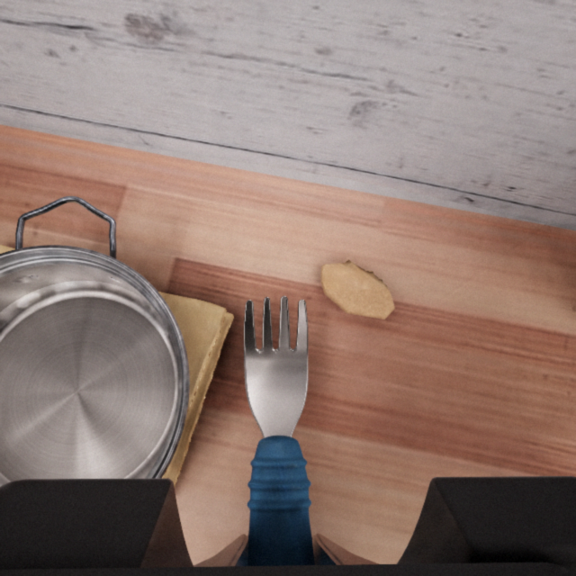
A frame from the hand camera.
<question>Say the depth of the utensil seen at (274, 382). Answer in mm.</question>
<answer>162 millimeters</answer>
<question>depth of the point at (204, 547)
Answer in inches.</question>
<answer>6.5 inches</answer>
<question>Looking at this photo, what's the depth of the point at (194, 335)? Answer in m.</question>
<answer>0.178 meters</answer>
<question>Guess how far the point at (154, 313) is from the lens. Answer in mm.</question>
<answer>178 millimeters</answer>
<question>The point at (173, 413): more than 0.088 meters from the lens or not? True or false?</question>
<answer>true</answer>
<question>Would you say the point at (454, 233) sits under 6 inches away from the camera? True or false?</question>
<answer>false</answer>
